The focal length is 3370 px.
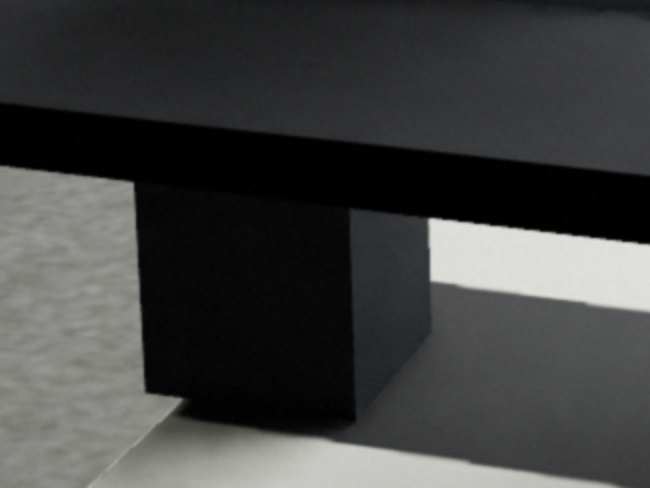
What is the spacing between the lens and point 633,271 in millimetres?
2262

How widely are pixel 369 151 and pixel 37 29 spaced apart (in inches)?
6.85

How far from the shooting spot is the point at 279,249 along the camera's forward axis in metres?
2.028

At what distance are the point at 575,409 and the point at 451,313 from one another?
168mm

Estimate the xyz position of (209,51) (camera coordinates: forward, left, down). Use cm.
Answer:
(120.3, 4.1, -6.9)

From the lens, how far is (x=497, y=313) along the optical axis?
220.4cm

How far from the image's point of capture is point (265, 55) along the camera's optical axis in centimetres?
119.7

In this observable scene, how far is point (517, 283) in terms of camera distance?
2.249 m

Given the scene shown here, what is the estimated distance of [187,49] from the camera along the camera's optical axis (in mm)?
1206

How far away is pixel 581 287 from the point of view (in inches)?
88.18

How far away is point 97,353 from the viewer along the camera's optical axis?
2.882 metres

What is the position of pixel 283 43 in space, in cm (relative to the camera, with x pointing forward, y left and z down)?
(120.9, 1.5, -7.2)

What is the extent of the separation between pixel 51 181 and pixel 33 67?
207.6cm

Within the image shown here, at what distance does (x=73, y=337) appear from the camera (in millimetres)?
2915

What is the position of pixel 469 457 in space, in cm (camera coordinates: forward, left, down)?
(200.8, -8.6, 12.6)

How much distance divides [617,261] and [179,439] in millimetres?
385
